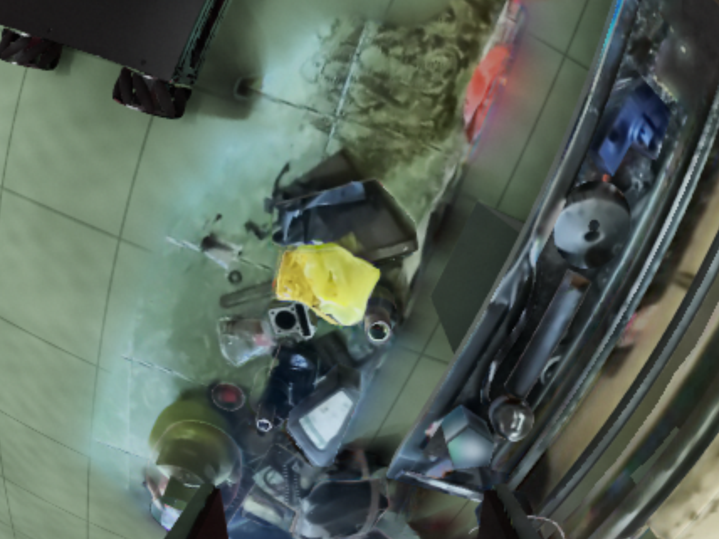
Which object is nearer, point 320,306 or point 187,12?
point 187,12

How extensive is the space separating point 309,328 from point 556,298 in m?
0.635

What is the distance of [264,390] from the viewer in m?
1.046

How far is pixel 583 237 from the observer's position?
1.537 feet

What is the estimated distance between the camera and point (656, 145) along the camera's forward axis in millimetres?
410

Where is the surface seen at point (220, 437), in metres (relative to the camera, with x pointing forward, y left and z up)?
(1.168, 0.380, -0.461)

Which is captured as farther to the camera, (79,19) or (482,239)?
(482,239)

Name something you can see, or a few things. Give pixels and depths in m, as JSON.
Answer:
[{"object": "yellow plastic bag", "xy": [321, 272], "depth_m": 0.954}, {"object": "dark scrap", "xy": [311, 224], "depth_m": 0.945}]

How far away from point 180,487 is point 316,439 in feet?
1.222

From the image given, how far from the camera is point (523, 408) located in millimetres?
508

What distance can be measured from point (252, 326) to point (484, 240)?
574 millimetres

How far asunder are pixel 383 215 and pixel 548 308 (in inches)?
20.27

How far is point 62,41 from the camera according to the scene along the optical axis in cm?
62.3

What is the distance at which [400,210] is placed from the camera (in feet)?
3.121

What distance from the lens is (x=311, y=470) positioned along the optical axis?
1.159 metres

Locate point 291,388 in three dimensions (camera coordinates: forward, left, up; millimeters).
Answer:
(1099, 167, -294)

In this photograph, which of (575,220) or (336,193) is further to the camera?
(336,193)

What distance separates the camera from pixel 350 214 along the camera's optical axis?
94.5cm
